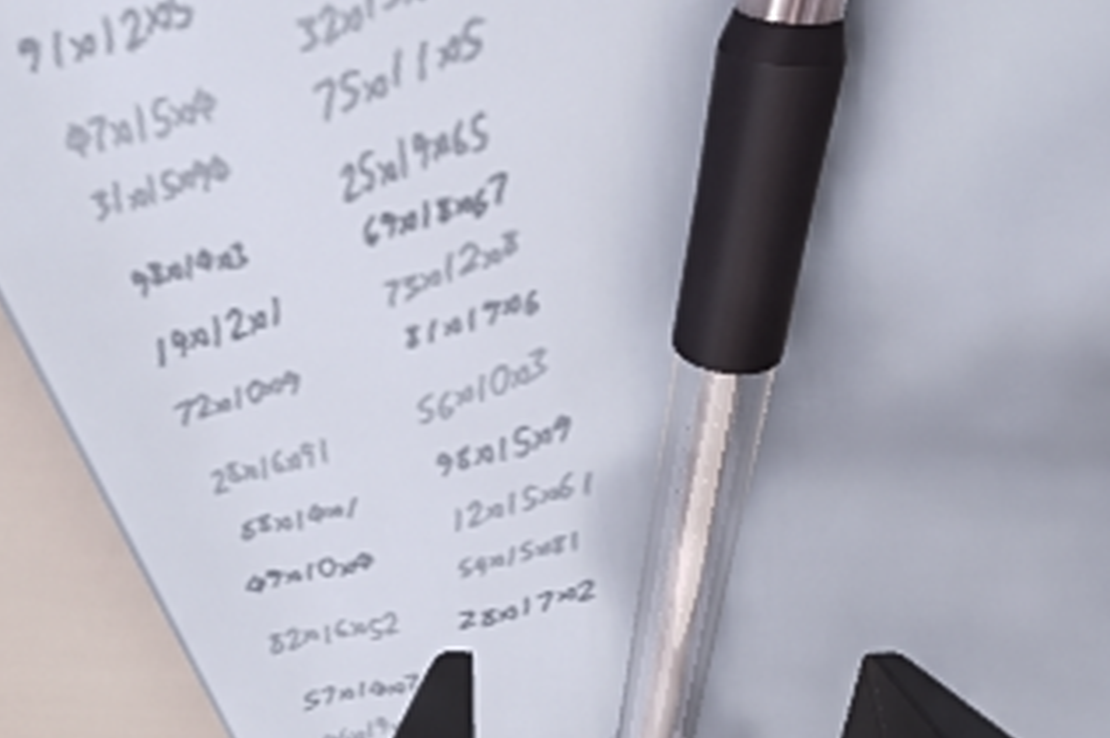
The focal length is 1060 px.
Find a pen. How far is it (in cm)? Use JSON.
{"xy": [754, 173], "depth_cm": 8.8}
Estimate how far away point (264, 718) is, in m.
0.14
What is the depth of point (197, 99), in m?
0.10
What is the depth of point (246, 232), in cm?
10.2
